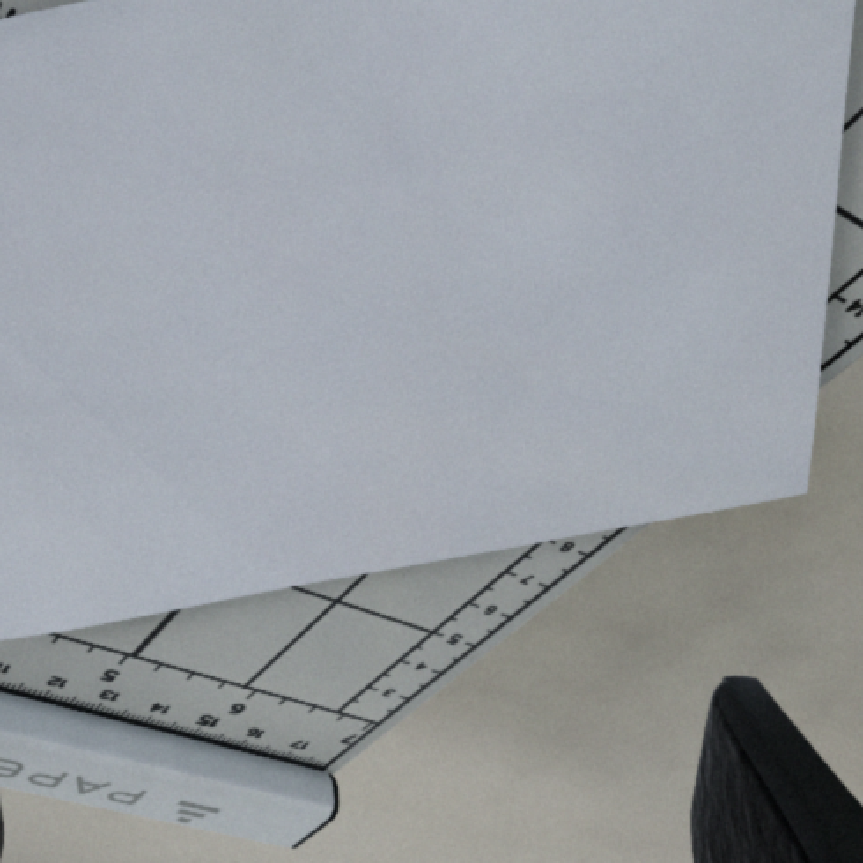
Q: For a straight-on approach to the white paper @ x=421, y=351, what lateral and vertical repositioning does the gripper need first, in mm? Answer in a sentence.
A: To point right at the white paper @ x=421, y=351, I need to shift 10 millimeters right and 28 millimeters up.
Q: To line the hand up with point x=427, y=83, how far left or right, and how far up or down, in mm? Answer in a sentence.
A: Aiming the tool tip at point x=427, y=83 without moving forward requires 9 millimeters right and 67 millimeters up.
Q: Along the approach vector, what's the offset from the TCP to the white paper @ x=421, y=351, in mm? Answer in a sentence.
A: Moving straight along its axis, the tool tip reaches the level of the white paper @ x=421, y=351 after 43 millimeters.
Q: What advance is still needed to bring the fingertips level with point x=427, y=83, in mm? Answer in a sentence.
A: Looking down the gripper's axis, the fingertips are behind point x=427, y=83 by 31 millimeters.
